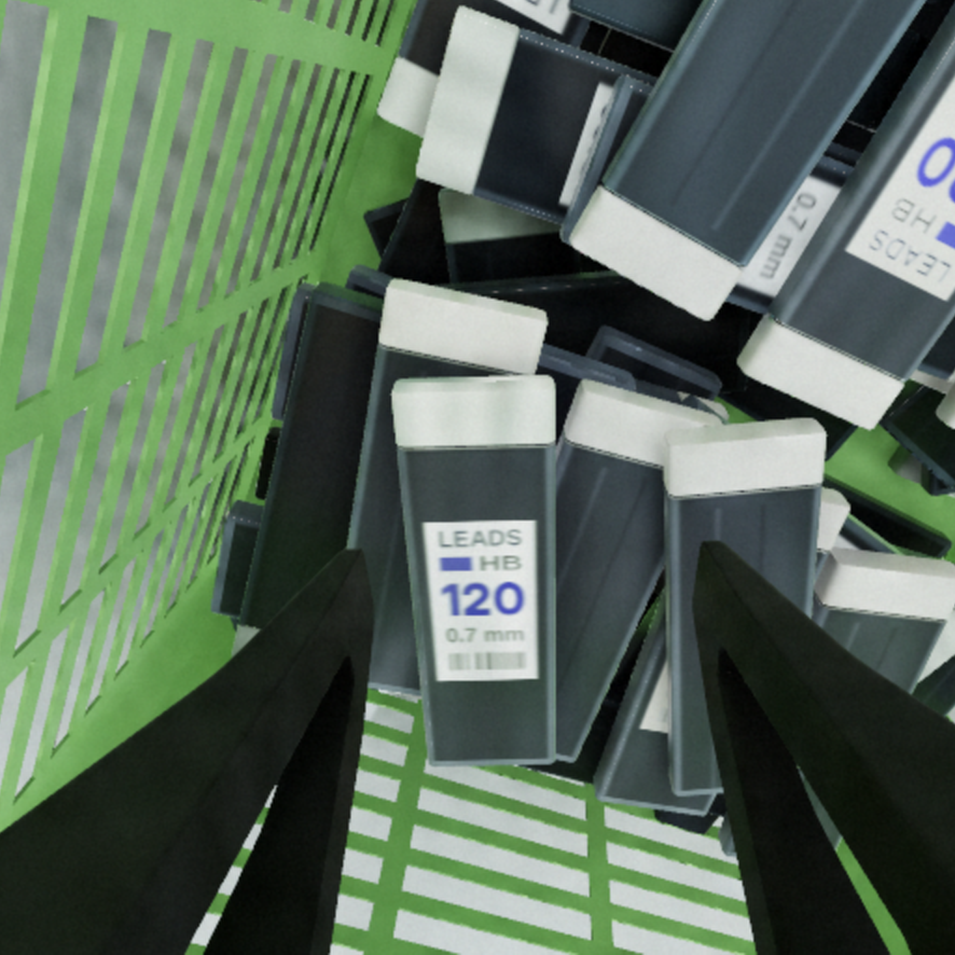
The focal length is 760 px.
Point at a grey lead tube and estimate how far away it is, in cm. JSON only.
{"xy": [459, 592], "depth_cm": 16.5}
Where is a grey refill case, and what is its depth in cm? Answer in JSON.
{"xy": [543, 88], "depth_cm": 14.4}
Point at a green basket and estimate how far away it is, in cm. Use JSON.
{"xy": [185, 648], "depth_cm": 22.1}
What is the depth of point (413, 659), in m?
0.182
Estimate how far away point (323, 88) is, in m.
0.147
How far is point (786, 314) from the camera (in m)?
0.147
